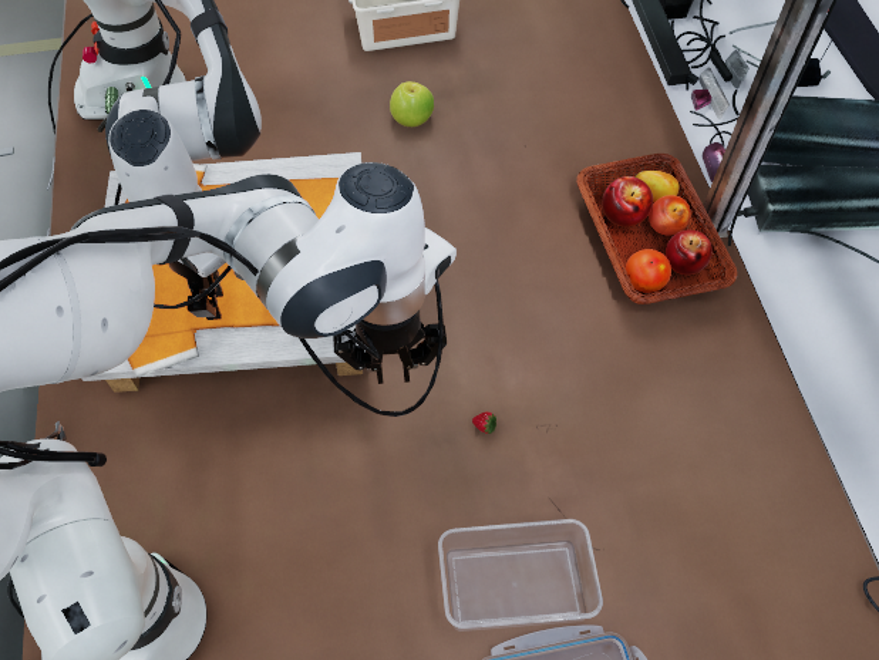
From the camera's point of view, which is nearer: the peach @ column 669, row 222 or the clear plastic box @ column 549, row 586?
Answer: The clear plastic box
Calculate the distance from the power supply @ column 778, row 192 to the board @ column 238, row 346.
Answer: 0.95 m
How wide does the hand have to open to take the green apple @ column 420, row 98?
Answer: 0.08 m
What does the red apple @ column 626, row 211 measure across?
Answer: 0.08 m
If you measured the clear plastic box @ column 549, row 586 with a tape, what would you get along its longest side?
Answer: 0.21 m
